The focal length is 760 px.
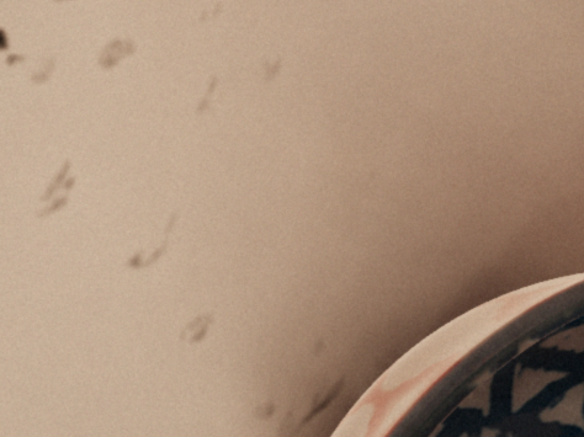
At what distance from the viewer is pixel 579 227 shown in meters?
0.15

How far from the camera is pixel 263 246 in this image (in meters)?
0.13

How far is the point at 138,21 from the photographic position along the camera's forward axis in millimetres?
124

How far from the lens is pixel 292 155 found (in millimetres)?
133

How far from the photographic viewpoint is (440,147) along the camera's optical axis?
141 millimetres

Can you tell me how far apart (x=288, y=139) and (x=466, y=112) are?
3.5 cm

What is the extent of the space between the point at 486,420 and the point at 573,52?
72 mm

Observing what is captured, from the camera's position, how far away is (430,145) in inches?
5.53

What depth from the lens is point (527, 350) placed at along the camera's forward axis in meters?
0.13

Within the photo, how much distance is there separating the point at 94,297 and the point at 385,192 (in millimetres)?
55

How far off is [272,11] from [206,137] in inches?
0.97

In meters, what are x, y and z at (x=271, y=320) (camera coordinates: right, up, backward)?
(-0.004, -0.018, -0.135)

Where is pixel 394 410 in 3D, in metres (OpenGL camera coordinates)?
(0.012, -0.022, -0.087)

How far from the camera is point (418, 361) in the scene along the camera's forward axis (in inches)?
3.82

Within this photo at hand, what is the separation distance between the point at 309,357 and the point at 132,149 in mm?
49

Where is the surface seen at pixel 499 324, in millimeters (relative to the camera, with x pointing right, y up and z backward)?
(23, -12, -86)

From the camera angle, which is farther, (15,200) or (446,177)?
(446,177)

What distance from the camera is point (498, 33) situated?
14.3cm

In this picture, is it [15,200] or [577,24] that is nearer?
[15,200]

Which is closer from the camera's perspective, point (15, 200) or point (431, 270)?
point (15, 200)
